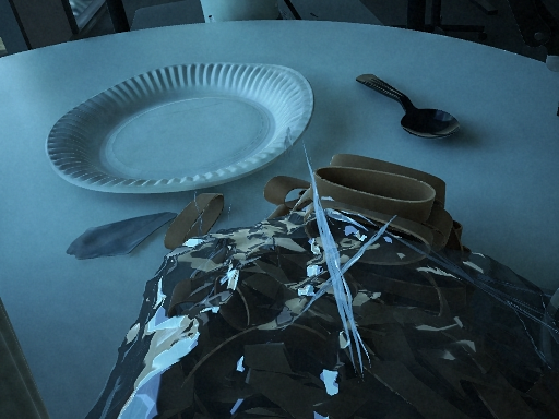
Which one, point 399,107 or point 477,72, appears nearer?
point 399,107

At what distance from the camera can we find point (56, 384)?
0.253m

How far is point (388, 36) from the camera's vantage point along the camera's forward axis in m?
0.581

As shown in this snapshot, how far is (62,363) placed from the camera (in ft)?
0.863

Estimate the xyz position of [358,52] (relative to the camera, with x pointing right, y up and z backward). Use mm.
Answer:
(84, 167, -552)

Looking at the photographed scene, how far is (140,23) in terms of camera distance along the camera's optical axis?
57.57 inches

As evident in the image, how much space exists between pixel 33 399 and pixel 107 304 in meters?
0.148

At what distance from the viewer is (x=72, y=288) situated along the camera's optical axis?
30.7 cm

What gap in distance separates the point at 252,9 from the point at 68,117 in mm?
358

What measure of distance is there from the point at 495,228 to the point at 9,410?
26.7 cm

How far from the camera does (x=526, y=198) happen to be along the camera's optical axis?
32.8 centimetres

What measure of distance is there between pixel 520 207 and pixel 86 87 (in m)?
0.448

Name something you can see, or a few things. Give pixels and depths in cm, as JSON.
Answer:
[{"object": "white paper plate", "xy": [203, 119], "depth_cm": 46.0}, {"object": "rubber band", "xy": [404, 226], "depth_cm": 20.2}, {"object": "black spoon", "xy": [438, 120], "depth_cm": 40.7}]

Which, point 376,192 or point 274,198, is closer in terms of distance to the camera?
point 376,192

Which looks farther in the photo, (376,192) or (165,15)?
(165,15)

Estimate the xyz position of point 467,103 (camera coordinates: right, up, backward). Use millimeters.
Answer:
(159, 90, -436)

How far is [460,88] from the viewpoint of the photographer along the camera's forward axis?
459 mm

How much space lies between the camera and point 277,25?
655 millimetres
